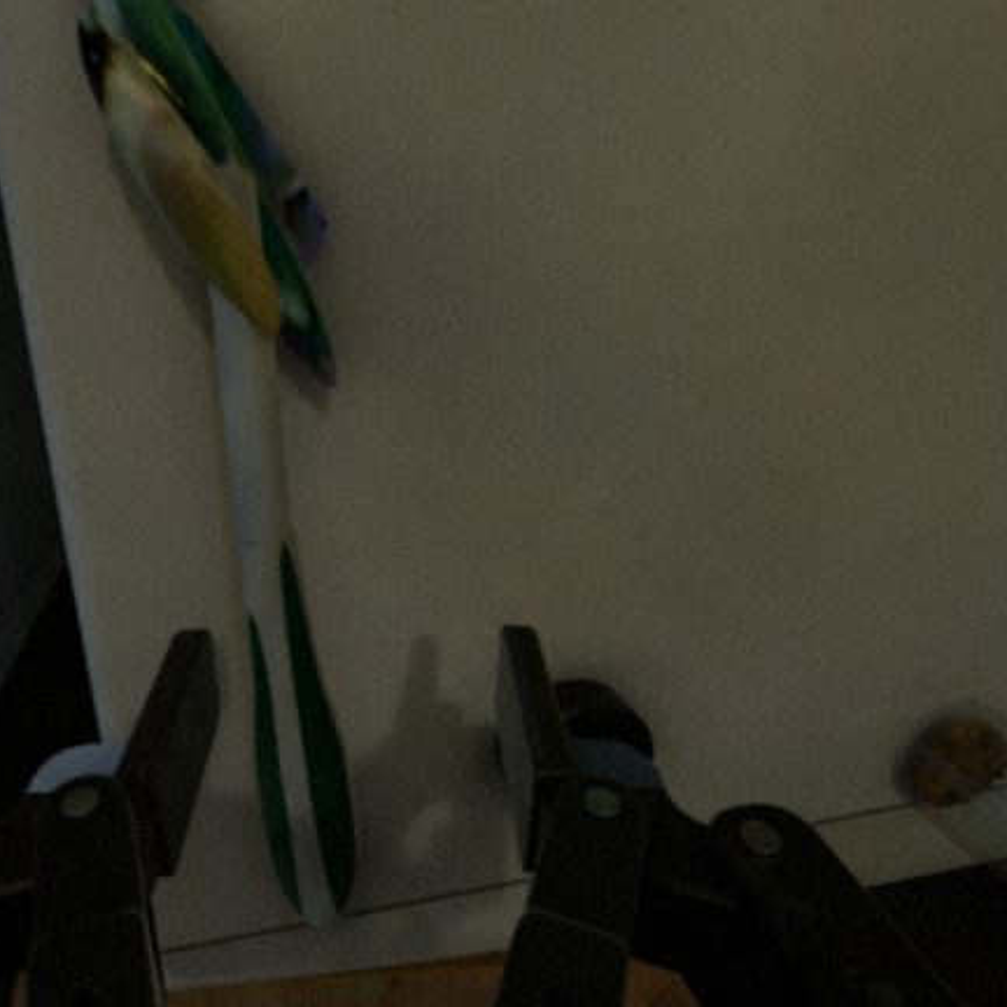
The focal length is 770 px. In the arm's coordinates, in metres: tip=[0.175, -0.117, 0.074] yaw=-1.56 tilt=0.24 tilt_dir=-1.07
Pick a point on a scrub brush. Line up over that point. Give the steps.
Scrub brush: pixel (231, 162)
Going straight down, the gripper lands at: (315, 527)
Offset right in the image ≈ -0.017 m
Offset up in the image ≈ 0.091 m
Image right, in the arm's axes = (cos(yaw), sin(yaw)) = (cos(-1.56), sin(-1.56)) = (0.011, -1.000)
Image up, in the arm's axes = (-sin(yaw), cos(yaw)) = (1.000, 0.011)
Move = offset right × image right + offset up × image up = -0.017 × (0.011, -1.000) + 0.091 × (1.000, 0.011) = (0.091, 0.018) m
Target = tip + move = (0.175, -0.117) + (0.091, 0.018) = (0.266, -0.099) m
Distance to move = √(0.091² + 0.018²) = 0.093 m
Lined up before moving (within 0.02 m)? 0.093 ≥ 0.02, so no
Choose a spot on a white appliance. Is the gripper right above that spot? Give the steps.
White appliance: pixel (318, 949)
Going straight down, the gripper lands at: (315, 527)
Offset right in the image ≈ -0.004 m
Offset up in the image ≈ -0.155 m
Image right, in the arm's axes = (cos(yaw), sin(yaw)) = (cos(-1.56), sin(-1.56)) = (0.011, -1.000)
Image up, in the arm's axes = (-sin(yaw), cos(yaw)) = (1.000, 0.011)
Move = offset right × image right + offset up × image up = -0.004 × (0.011, -1.000) + (-0.155) × (1.000, 0.011) = (-0.155, 0.002) m
Target = tip + move = (0.175, -0.117) + (-0.155, 0.002) = (0.020, -0.115) m
Distance to move = √((-0.155)² + 0.002²) = 0.155 m
Lined up (within 0.02 m)? 0.155 ≥ 0.02, so no
